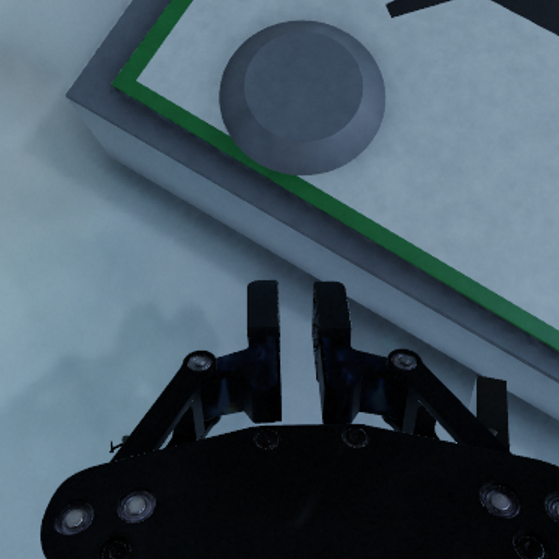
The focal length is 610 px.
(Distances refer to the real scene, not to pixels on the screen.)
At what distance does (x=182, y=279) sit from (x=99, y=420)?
2.34 inches

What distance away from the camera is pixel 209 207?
0.718ft

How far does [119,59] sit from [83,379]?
0.380 feet

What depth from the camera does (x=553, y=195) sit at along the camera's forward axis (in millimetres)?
175

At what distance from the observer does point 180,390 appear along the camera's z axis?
12.8 cm

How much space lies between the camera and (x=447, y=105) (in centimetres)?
17.8

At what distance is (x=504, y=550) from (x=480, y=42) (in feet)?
0.47

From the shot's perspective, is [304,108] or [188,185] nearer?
[304,108]

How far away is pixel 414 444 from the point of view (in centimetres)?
11.2

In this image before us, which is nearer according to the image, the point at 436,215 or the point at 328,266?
the point at 436,215

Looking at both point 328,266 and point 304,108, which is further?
point 328,266

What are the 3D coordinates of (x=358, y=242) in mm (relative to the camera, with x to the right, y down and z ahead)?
(23, -11, 176)

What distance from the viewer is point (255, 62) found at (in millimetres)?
172

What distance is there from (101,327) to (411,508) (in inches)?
6.08

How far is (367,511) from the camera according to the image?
10.2cm

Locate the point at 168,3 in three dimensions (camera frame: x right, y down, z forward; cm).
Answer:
(-3.5, -8.7, 18.6)

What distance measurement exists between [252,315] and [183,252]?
93mm

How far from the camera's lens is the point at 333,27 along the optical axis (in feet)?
0.59

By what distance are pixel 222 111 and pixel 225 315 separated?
8.2 centimetres

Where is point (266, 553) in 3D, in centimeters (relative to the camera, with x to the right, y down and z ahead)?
(-0.2, 4.2, 9.6)

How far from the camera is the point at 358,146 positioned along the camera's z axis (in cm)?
17.5
